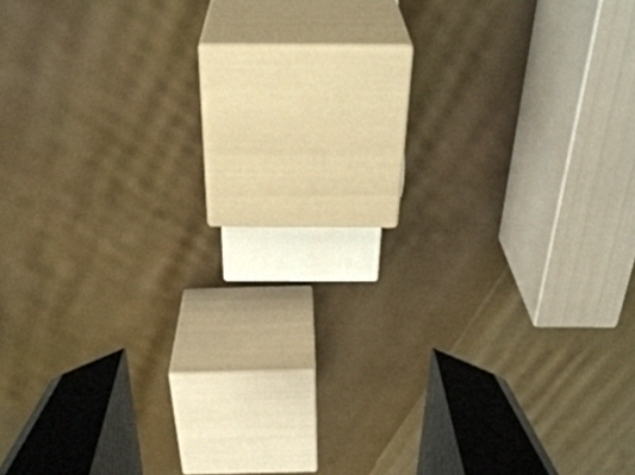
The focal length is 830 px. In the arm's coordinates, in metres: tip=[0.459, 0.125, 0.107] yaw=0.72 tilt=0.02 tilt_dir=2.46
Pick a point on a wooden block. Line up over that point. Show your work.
Wooden block: pixel (225, 401)
Going straight down, the gripper lands at: (289, 277)
Offset right in the image ≈ -0.012 m
Offset up in the image ≈ -0.020 m
Image right, in the arm's axes = (cos(yaw), sin(yaw)) = (cos(0.72), sin(0.72)) = (0.752, 0.659)
Image up, in the arm's axes = (-sin(yaw), cos(yaw)) = (-0.659, 0.752)
Move = offset right · image right + offset up · image up = -0.012 · (0.752, 0.659) + (-0.020) · (-0.659, 0.752) = (0.004, -0.023) m
Goal = tip + move = (0.459, 0.125) + (0.004, -0.023) = (0.463, 0.102) m
Distance to move = √(0.004² + (-0.023)²) = 0.023 m
Already lined up (within 0.02 m)? 0.023 ≥ 0.02, so no
